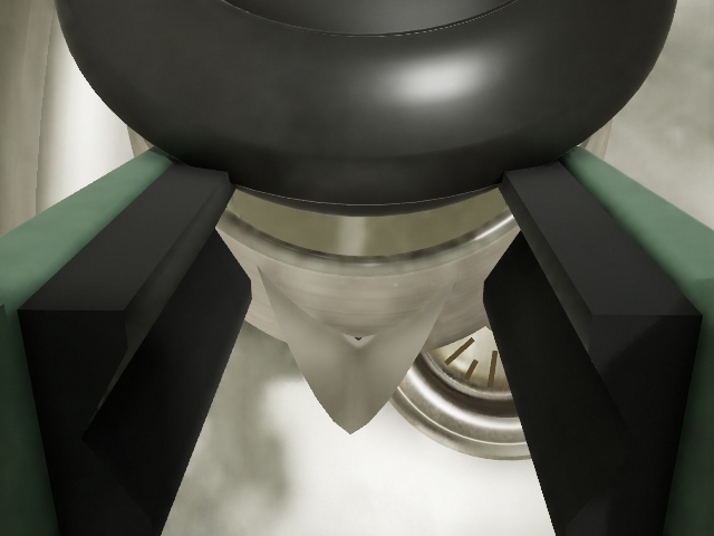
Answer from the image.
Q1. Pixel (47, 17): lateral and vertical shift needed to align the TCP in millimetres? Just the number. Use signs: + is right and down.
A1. [-134, -15]

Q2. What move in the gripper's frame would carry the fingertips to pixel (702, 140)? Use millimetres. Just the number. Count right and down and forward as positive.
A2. [+140, +35, +226]

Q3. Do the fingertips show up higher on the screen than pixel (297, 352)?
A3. yes

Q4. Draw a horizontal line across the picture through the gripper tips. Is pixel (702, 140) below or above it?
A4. above

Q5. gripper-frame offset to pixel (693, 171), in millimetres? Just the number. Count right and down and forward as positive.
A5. [+137, +48, +221]

